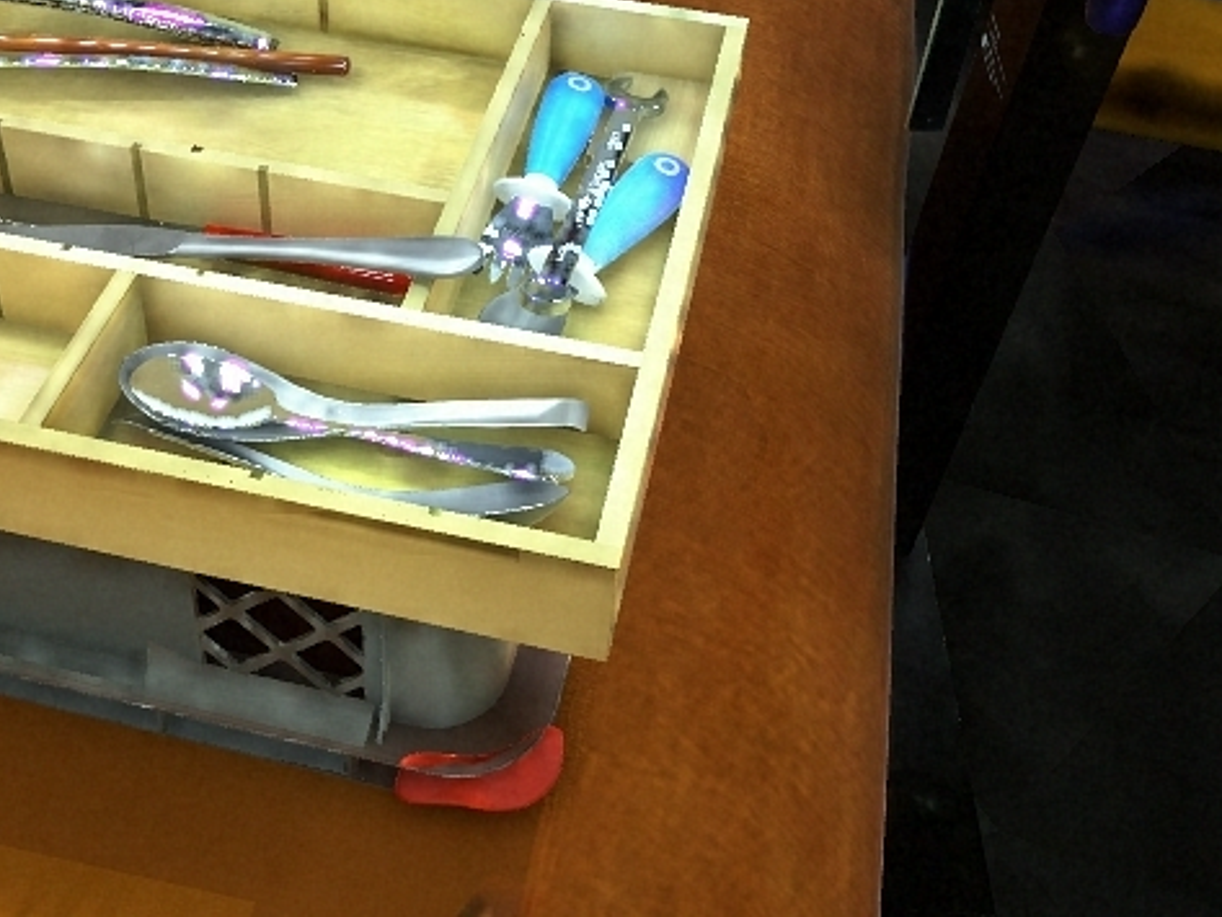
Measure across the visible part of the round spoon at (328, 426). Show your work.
Real span ≈ 13.7 cm
Edge pixels: (131, 373), (530, 480)
Span in pixels = √((530 - 131)² + (480 - 373)²) = 413 px
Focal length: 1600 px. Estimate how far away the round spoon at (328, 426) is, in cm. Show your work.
Depth = focal length × real span / span in pixels = 1600 × 13.7 / 413 = 53.1 cm
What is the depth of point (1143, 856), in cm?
106.4
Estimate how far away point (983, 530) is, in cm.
125.9
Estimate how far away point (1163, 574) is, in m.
1.241
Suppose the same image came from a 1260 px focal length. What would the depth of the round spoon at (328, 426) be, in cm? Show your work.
Depth = focal length × real span / span in pixels = 1260 × 13.7 / 413 = 41.8 cm
